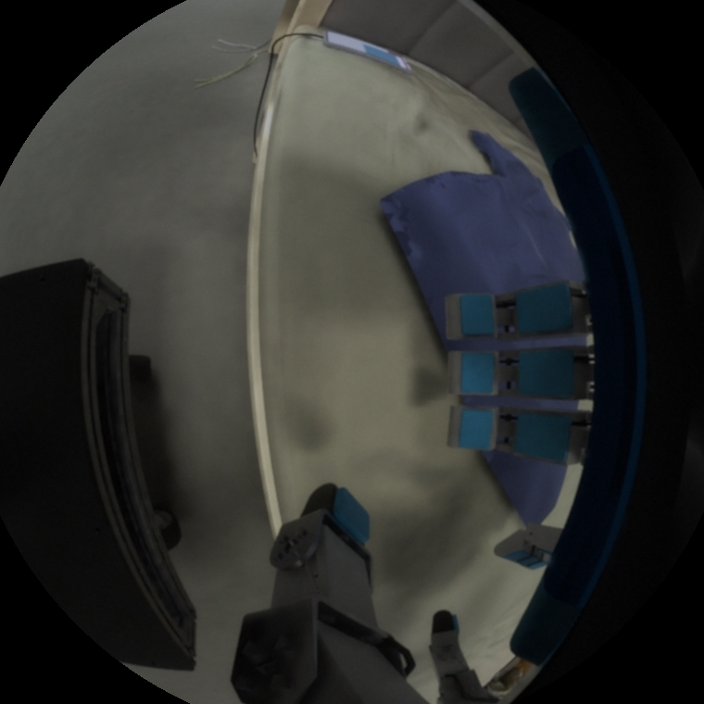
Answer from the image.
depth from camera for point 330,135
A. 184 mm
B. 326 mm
A.
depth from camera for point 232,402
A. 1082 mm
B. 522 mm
B.
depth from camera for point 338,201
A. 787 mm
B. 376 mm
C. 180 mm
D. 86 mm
C.
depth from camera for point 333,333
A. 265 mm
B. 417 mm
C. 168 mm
C.
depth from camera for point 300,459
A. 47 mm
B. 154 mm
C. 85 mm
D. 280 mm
B.
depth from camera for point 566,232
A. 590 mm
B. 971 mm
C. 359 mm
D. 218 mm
C.
